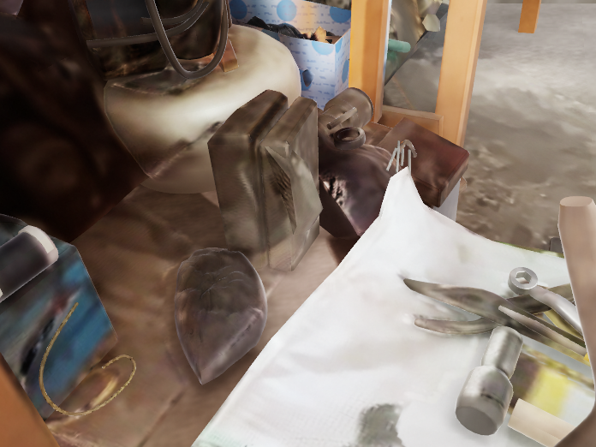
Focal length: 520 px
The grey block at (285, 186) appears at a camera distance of 21 inches.
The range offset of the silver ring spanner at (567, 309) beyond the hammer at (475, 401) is 2 inches.
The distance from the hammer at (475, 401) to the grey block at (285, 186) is 11 inches.
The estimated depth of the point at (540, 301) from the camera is 15 inches.
